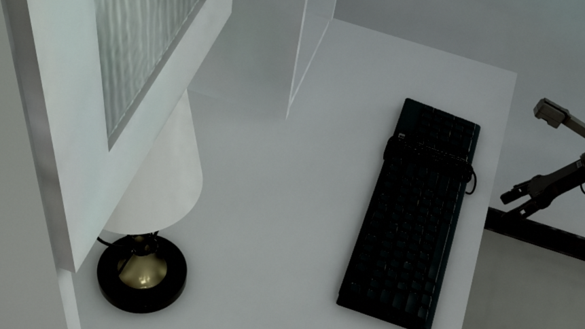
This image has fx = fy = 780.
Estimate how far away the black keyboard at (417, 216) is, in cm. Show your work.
Actual size ≈ 14.1 cm
Edges: (370, 201), (455, 229)
Size in pixels = √((455 - 370)² + (229 - 201)²) = 89 px
Distance = focal length · actual size / size in pixels = 780 · 14.1 / 89 = 123.6 cm
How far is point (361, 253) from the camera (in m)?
1.153
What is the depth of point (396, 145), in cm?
130.1
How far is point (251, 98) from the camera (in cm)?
132.9
